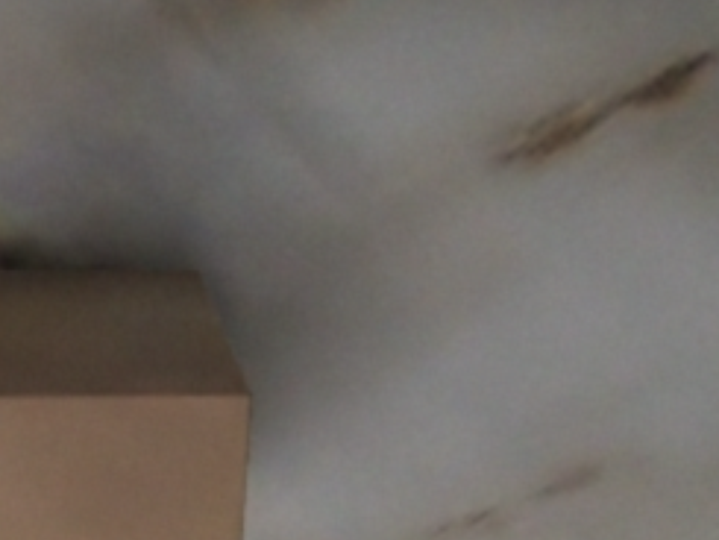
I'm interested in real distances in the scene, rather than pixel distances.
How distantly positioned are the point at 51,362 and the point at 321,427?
0.087 meters

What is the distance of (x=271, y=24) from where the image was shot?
0.520ft

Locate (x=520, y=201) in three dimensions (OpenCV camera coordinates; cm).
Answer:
(2.9, -1.4, 18.8)

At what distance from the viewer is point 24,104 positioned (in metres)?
0.145

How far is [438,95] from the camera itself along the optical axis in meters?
0.175

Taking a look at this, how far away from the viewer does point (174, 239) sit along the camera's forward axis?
16.5cm

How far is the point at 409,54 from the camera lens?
0.558ft

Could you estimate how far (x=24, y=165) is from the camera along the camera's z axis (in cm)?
14.9

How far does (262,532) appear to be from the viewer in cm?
19.5

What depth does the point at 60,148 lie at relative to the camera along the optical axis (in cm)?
15.0

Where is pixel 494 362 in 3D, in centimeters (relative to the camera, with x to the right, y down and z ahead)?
(2.6, 2.1, 19.9)

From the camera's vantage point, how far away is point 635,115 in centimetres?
19.1

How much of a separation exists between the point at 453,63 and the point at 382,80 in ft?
0.045

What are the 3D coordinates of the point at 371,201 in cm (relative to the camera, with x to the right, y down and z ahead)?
(-0.1, -1.4, 17.7)
